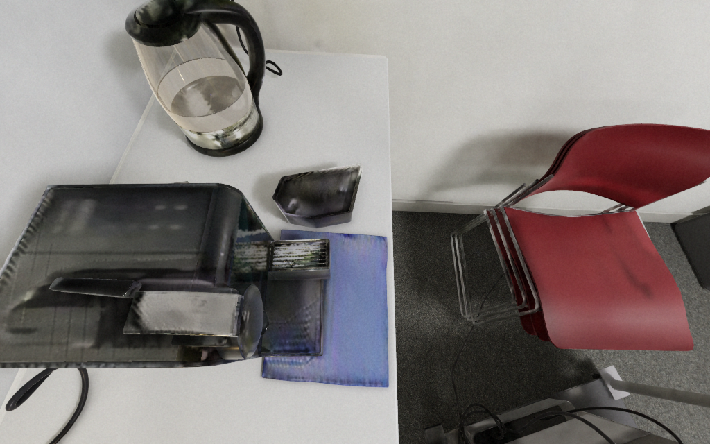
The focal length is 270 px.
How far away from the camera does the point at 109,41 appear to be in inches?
20.93

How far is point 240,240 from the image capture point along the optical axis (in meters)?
0.288

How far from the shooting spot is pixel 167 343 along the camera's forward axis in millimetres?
212

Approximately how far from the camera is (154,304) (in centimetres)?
21.0

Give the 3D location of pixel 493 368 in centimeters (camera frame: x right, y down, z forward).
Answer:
(64.1, 67.6, 123.5)

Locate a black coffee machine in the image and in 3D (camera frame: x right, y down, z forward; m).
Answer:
(196, 310), at (-0.124, 0.069, 0.209)

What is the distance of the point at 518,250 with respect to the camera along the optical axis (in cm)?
90.1

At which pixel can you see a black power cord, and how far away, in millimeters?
[39,378], 334 millimeters

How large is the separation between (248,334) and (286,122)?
0.522m

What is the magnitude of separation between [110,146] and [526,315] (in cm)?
124.1

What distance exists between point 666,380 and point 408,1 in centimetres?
192.0

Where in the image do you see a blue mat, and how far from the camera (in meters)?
(366, 324), 0.448 meters

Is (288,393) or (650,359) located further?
(650,359)

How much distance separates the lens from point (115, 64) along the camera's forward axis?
0.546 m

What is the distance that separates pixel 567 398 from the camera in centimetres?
113.2

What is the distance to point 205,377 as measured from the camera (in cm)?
41.4

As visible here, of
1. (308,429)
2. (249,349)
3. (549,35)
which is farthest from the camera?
(549,35)

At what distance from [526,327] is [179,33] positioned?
116.4cm

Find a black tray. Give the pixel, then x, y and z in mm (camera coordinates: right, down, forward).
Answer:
(310, 209), at (-82, -24, 499)

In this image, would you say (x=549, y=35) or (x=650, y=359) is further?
(x=650, y=359)

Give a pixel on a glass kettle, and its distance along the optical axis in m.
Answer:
(221, 89), 0.470 m

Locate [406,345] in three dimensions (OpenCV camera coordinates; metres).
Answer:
(0.244, 0.586, 1.262)
